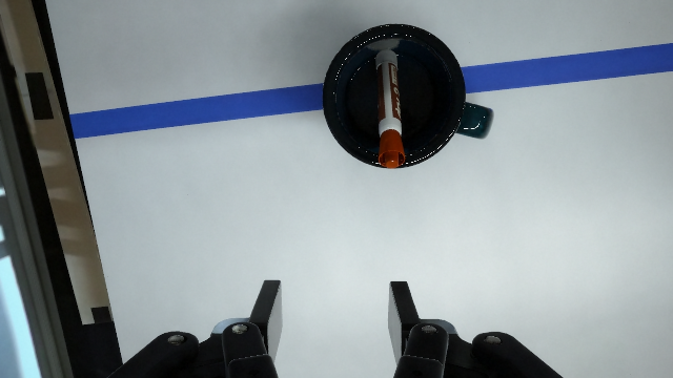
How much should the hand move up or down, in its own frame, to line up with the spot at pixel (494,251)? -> Down by 7.3cm.
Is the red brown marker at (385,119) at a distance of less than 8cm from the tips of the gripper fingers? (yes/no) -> No.
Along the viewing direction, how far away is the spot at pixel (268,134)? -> 45.6cm.
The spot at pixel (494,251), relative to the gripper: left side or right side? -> Right.
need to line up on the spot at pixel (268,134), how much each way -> Left by 6.4cm / up by 3.5cm.
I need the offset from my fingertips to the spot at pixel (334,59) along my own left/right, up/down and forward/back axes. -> Left by 0.1cm / up by 10.2cm / forward by 17.6cm.
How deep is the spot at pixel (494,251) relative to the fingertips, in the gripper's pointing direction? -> 24.8cm.
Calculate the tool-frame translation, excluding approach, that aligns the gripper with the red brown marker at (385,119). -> Right by 3.7cm / up by 5.9cm.
